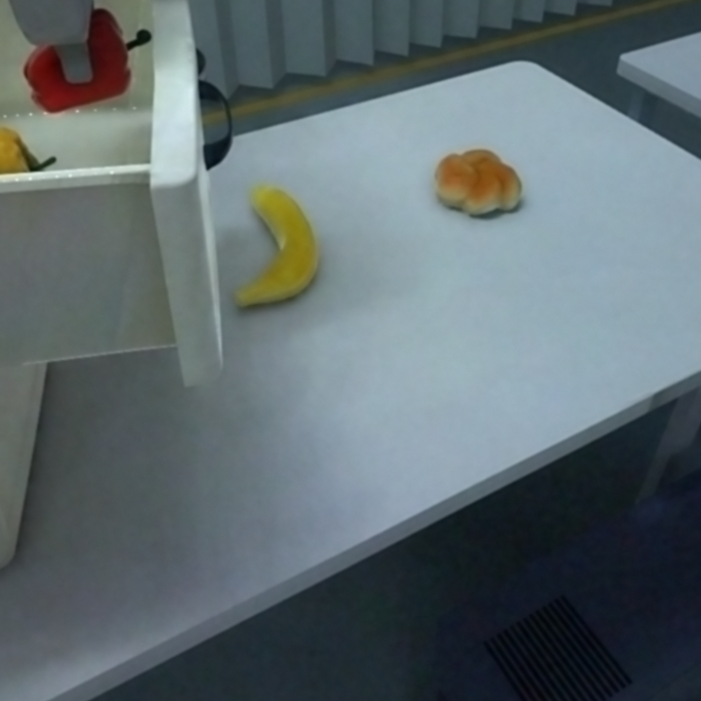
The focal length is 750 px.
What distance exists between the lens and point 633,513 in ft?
3.11

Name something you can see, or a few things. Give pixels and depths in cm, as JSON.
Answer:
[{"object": "yellow banana", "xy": [294, 253], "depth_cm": 74.1}, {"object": "round bread", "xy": [492, 184], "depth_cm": 82.4}]

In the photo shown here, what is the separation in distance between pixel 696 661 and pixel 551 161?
1.932 feet

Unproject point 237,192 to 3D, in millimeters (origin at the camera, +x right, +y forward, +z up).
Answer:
(-135, 884, 191)

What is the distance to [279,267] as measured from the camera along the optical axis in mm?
731

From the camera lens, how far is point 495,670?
0.82 metres

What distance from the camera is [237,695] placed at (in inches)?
47.89

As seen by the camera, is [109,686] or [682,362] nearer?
[109,686]

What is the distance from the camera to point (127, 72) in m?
0.54

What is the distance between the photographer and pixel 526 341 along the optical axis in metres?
0.70

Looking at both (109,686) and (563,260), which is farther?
(563,260)

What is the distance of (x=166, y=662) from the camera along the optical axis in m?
1.25

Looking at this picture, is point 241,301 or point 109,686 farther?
point 241,301

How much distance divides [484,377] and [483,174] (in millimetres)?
285

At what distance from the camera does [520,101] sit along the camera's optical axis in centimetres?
103.4

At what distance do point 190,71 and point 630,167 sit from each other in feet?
2.10

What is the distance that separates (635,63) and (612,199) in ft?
1.28

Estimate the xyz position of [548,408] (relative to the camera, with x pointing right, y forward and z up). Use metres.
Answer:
(0.169, 0.640, -0.048)
